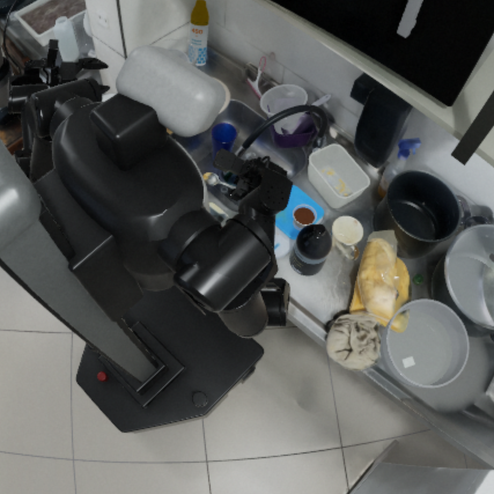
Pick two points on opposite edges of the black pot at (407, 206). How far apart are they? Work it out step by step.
Physical span ≈ 21.5 cm
Opposite edges: (388, 184), (444, 240)
Span in pixels = √((444 − 388)² + (240 − 184)²) = 79 px
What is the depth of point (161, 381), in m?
1.37
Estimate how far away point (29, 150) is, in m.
0.95
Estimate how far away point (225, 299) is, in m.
0.59
